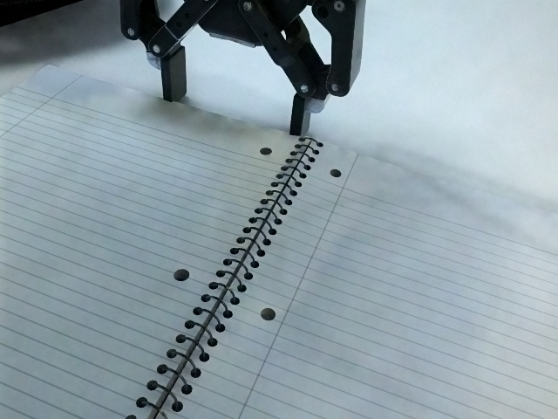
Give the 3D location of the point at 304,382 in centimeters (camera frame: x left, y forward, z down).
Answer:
(-1.1, 23.0, 7.3)

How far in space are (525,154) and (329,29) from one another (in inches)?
6.66

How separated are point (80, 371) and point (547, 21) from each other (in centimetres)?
52.5

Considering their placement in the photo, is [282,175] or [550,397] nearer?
[550,397]

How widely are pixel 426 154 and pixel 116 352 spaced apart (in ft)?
0.760

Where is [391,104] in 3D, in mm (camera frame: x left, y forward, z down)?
(-83, 401, -78)

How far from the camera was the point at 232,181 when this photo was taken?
31.5 centimetres

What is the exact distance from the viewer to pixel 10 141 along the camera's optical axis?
1.074ft

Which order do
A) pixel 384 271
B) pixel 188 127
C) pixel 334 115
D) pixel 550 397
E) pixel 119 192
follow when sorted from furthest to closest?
1. pixel 334 115
2. pixel 188 127
3. pixel 119 192
4. pixel 384 271
5. pixel 550 397

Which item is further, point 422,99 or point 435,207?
point 422,99

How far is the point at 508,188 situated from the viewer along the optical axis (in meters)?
0.340

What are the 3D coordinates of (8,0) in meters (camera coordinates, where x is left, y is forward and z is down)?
(0.190, 0.382, -0.147)

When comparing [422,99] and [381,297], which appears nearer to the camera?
[381,297]

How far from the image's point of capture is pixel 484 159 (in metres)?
0.360

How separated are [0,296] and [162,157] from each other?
0.121 meters

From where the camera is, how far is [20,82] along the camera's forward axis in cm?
38.7

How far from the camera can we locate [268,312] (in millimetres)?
257

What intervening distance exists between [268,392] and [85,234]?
0.125 meters

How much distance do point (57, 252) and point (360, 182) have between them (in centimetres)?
17.1

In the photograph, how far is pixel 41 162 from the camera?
316 mm

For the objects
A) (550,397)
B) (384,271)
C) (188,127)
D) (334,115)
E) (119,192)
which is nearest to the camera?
(550,397)

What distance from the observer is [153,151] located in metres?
0.331

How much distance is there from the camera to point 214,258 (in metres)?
0.271
